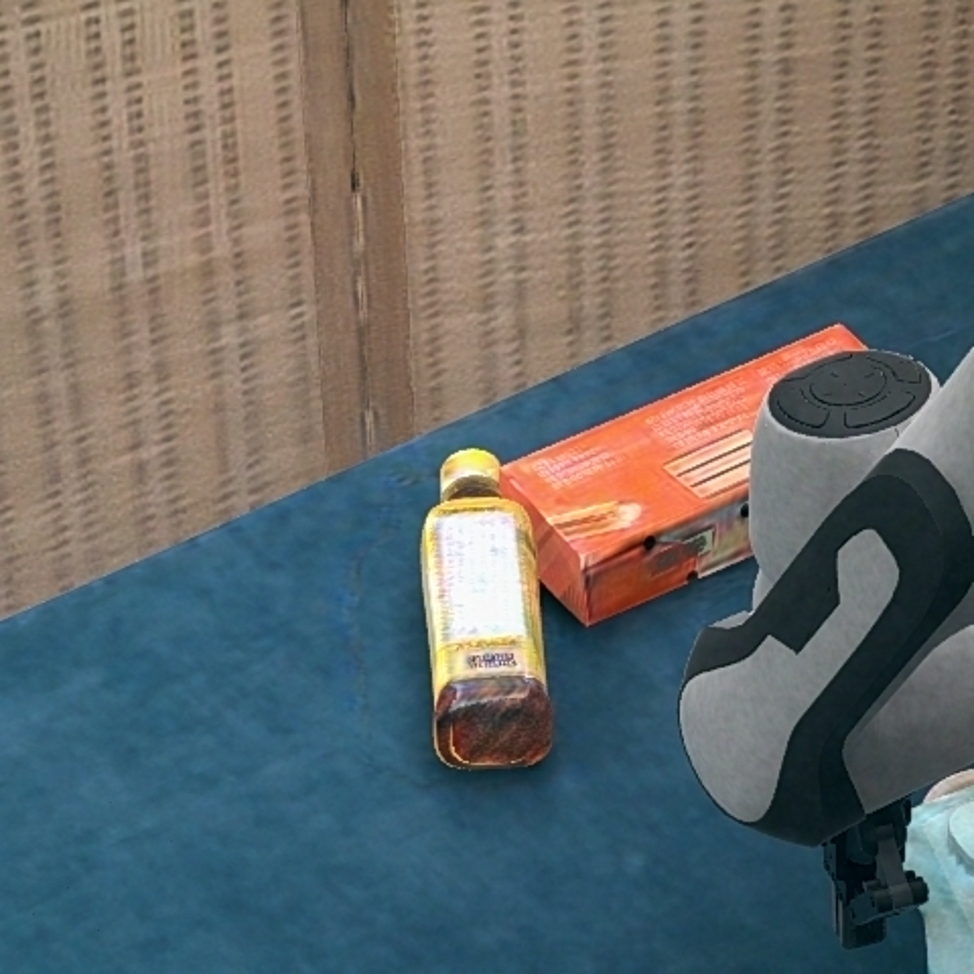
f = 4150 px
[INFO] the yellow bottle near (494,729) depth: 2.14 m
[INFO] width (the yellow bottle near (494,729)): 0.06 m
